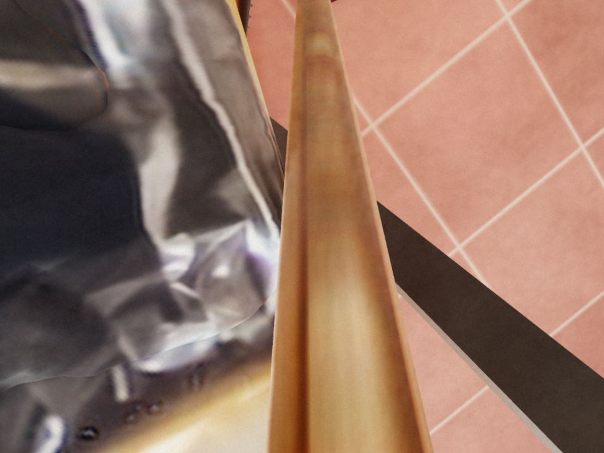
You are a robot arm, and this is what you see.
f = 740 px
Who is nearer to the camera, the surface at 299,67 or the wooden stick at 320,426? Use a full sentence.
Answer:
Looking at the surface at 299,67 and the wooden stick at 320,426, the camera sits closer to the wooden stick at 320,426.
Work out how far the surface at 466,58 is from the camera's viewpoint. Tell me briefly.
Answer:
The surface at 466,58 sits 1333 mm from the camera.
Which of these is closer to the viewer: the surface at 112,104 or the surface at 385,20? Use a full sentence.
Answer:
Comparing how far the surface at 112,104 and the surface at 385,20 are from the camera, the nearer is the surface at 112,104.
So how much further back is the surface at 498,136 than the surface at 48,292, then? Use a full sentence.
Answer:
The additional distance from the camera to the surface at 498,136, beyond the surface at 48,292, is 1196 mm.
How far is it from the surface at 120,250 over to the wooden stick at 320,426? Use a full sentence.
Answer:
The actual distance between the surface at 120,250 and the wooden stick at 320,426 is close to 118 mm.
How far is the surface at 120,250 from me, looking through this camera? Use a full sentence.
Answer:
By my estimate, the surface at 120,250 is 198 mm from the camera.
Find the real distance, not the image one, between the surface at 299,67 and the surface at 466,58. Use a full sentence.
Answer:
The distance separating the surface at 299,67 and the surface at 466,58 is roughly 1111 mm.
